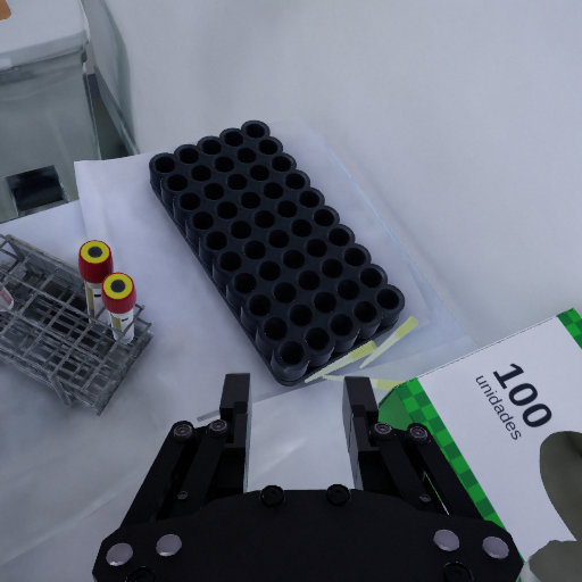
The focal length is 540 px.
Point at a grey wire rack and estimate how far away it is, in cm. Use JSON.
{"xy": [33, 257], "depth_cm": 32.3}
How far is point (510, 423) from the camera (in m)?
0.259
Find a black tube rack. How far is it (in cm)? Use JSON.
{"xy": [289, 310], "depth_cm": 32.9}
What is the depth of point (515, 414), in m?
0.262
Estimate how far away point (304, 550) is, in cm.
11.7
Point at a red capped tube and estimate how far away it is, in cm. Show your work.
Location: (114, 288)
Edges: (118, 271), (118, 313)
Apparent span = 313 - 271 = 42 px
Actual span: about 2.1 cm
Distance from the camera = focal length * actual span / apparent span = 540 * 2.1 / 42 = 27.0 cm
